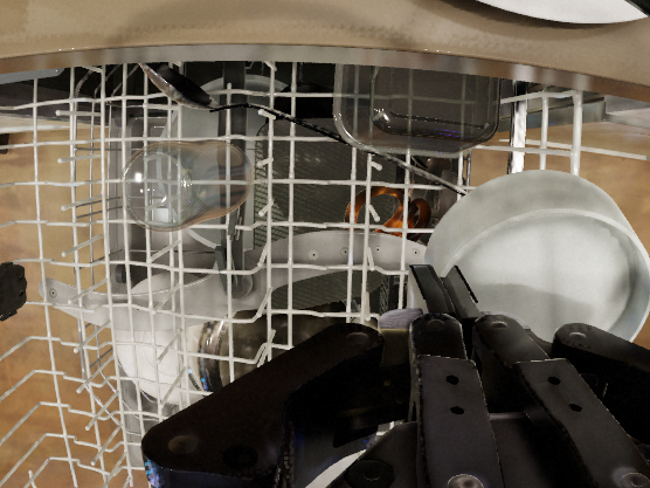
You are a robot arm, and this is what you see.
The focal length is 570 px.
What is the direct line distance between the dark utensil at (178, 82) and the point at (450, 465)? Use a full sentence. The vector from the dark utensil at (178, 82) to the point at (450, 465) has a length of 46.6 centimetres.
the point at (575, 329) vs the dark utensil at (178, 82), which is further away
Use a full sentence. Of the point at (575, 329) and the dark utensil at (178, 82), the one with the larger depth is the dark utensil at (178, 82).
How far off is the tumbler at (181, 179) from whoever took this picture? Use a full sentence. Measured from the camera, the tumbler at (181, 179) is 37.5 centimetres away.
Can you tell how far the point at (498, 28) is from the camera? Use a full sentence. The camera is separated from the point at (498, 28) by 19.9 centimetres.
